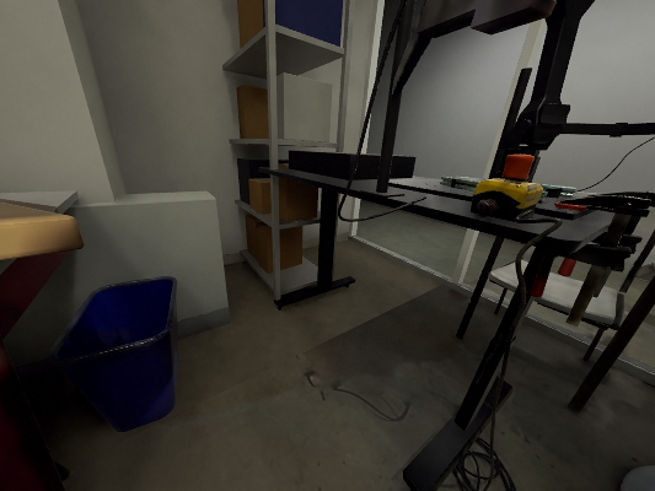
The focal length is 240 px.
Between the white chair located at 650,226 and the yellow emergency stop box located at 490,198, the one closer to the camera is the yellow emergency stop box.
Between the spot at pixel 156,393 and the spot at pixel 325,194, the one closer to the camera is the spot at pixel 156,393.
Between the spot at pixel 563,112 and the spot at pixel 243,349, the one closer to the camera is the spot at pixel 563,112.
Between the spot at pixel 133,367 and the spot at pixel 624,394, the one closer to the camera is the spot at pixel 133,367.
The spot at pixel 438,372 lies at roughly 109.4 centimeters from the camera.
